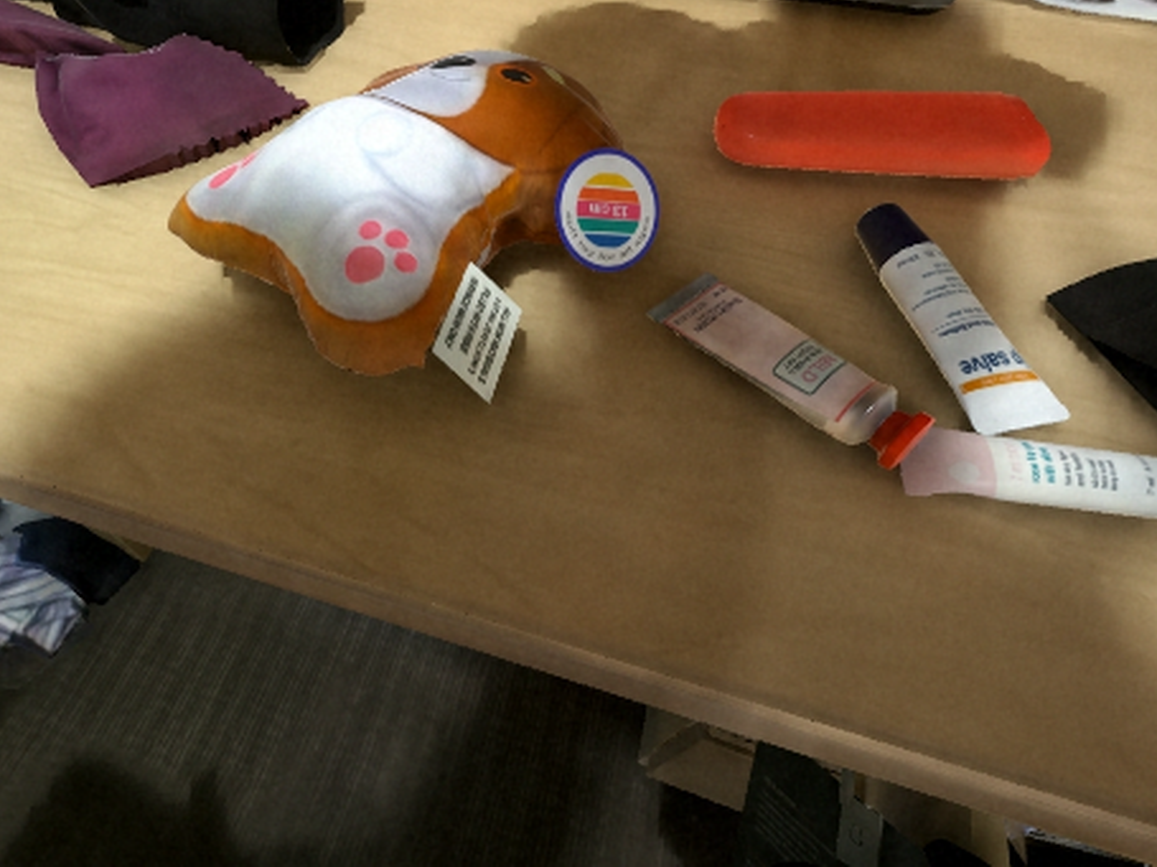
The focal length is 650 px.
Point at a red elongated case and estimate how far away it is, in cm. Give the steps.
Pixel: (814, 138)
Edge pixels: (714, 123), (1049, 137)
Span in pixels = √((1049 - 714)² + (137 - 123)²) = 335 px
Physical span ≈ 12.1 cm
Distance = focal length · physical span / span in pixels = 650 · 12.1 / 335 = 23.5 cm
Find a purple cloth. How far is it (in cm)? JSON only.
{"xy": [80, 82], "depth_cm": 26.6}
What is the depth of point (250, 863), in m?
0.731
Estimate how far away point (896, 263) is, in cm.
20.8
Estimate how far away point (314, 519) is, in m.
0.171
